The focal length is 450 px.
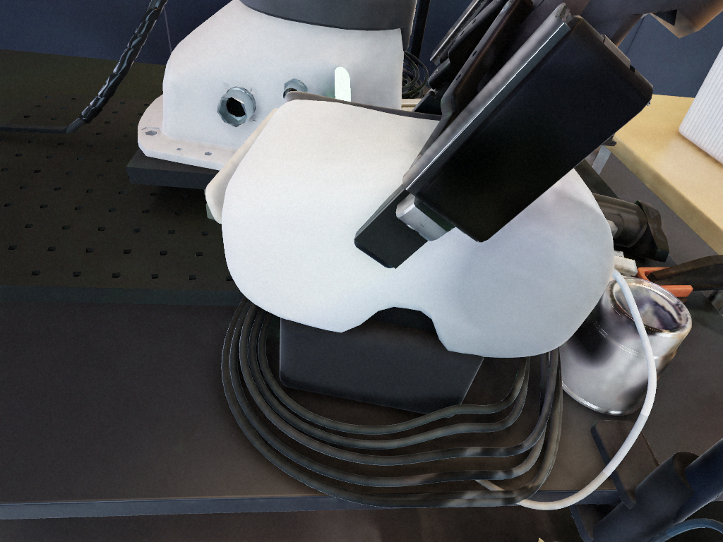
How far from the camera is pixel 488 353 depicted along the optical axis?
22.6 cm

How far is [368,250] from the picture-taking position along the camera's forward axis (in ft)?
0.59

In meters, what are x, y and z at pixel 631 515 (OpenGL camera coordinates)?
(0.148, -0.134, -0.248)

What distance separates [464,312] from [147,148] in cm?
27.2

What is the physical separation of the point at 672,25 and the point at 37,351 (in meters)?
0.35

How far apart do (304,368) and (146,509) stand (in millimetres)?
105

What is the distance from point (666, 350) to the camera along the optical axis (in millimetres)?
261

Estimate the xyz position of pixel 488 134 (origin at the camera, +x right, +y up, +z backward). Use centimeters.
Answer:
(3.2, 3.5, -11.6)

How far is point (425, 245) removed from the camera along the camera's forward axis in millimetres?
182

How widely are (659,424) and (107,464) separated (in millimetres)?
329

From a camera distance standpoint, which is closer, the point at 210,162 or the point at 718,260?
the point at 210,162

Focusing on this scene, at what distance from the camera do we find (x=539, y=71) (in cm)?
10.5

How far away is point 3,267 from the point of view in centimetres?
30.7

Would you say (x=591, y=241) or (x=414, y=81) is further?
(x=414, y=81)

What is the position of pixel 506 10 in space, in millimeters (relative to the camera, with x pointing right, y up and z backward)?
(46, 83, -145)

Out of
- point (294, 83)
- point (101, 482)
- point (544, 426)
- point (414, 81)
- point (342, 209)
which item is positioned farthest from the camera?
point (414, 81)

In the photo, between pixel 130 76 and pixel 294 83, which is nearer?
pixel 294 83

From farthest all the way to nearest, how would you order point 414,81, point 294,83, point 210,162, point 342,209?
point 414,81
point 210,162
point 294,83
point 342,209

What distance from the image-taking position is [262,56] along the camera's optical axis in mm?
309

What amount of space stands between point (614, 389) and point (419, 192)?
0.23 m

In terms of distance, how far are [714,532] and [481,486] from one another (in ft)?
3.88

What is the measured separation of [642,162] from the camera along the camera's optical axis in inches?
23.71

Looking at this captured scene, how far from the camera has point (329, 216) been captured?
0.587ft
